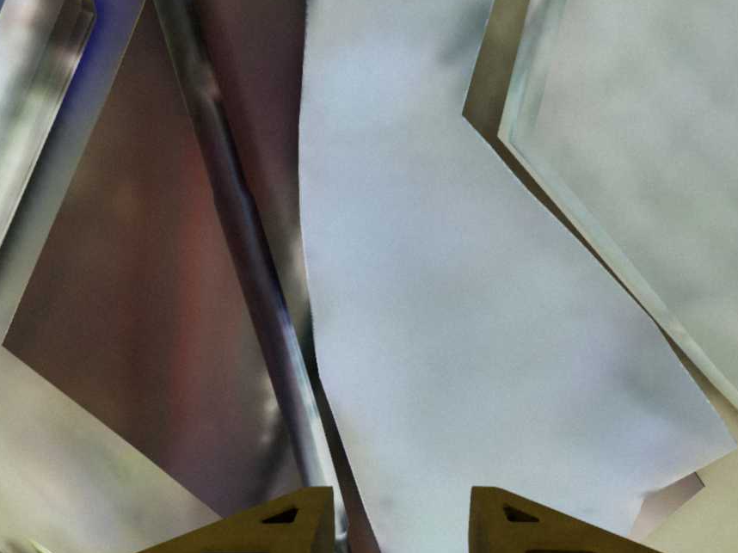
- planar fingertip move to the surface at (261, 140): 1 in left; 2 in up
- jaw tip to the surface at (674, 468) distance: 3 in
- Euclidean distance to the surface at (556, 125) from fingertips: 3 in
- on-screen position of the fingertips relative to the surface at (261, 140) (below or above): below
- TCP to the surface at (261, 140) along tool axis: 2 in
